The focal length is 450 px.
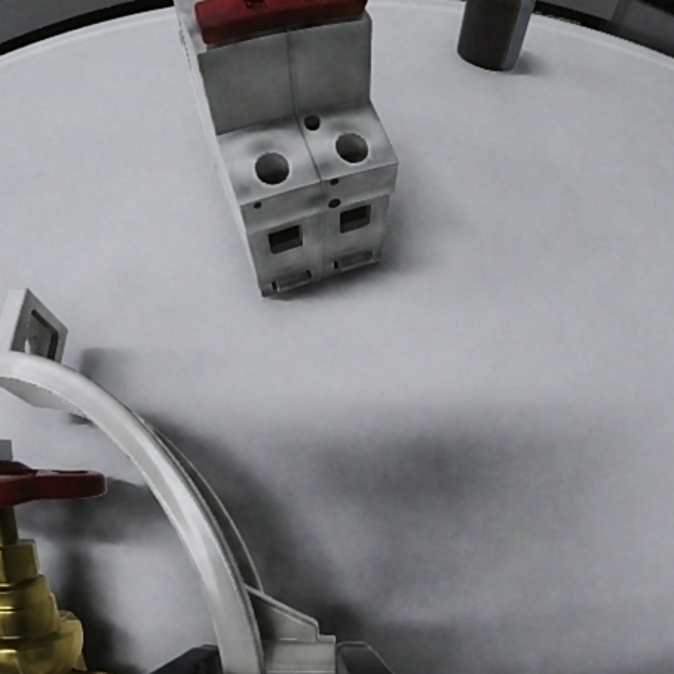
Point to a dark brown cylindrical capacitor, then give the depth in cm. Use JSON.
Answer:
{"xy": [490, 15], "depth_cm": 14.9}

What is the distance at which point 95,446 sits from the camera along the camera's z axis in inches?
3.88

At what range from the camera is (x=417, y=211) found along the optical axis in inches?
5.16

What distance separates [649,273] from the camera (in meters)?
0.12

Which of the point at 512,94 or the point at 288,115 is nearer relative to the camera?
the point at 288,115

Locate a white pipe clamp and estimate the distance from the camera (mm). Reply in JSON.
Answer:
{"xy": [267, 646], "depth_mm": 59}

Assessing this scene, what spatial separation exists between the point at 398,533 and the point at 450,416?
0.099 feet

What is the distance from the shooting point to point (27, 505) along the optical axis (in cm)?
9.1

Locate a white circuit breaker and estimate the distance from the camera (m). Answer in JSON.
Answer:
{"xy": [309, 223], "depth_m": 0.098}

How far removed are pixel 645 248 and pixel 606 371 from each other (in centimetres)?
5.6

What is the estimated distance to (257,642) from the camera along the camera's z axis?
55 mm

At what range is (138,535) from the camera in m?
0.09

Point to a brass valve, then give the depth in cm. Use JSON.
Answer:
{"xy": [18, 649], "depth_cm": 5.3}

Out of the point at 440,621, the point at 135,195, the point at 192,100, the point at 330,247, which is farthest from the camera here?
the point at 192,100

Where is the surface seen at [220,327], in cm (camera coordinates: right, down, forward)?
(-3.0, -0.3, 11.3)

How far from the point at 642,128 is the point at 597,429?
15.8cm

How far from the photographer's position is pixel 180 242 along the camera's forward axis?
126 mm

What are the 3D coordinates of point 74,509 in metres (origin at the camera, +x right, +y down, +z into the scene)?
(-0.064, 0.041, 0.091)

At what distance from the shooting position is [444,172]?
0.457ft

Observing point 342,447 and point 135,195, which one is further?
point 135,195

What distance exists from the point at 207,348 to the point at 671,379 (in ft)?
0.43
